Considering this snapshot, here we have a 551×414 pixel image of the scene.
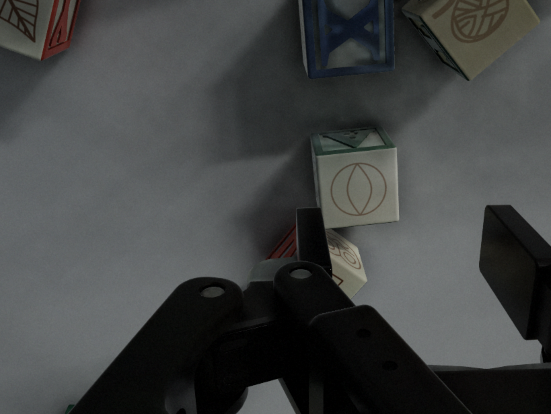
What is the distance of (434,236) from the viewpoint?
0.26m

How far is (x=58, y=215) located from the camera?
0.832 ft

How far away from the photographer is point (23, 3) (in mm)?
191

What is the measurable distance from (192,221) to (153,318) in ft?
0.48

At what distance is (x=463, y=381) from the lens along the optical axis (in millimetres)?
94

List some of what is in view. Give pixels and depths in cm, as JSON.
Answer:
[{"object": "letter block", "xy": [356, 39], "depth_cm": 19.6}]

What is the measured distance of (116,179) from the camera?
9.74 inches

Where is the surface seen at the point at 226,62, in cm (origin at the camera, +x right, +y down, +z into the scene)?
(-1.9, -5.6, 22.9)

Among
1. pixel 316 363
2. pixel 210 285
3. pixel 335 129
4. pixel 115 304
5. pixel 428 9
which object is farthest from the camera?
pixel 115 304

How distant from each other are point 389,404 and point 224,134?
174 millimetres

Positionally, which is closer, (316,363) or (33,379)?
(316,363)

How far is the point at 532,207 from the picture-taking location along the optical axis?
0.26 metres

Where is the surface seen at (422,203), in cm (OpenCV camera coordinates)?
(6.4, -0.1, 25.3)

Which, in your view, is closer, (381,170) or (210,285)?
(210,285)

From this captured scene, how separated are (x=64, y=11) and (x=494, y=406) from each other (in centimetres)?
18.5

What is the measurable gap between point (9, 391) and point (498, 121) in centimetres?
25.9

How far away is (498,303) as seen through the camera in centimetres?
27.4

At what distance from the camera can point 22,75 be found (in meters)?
0.23
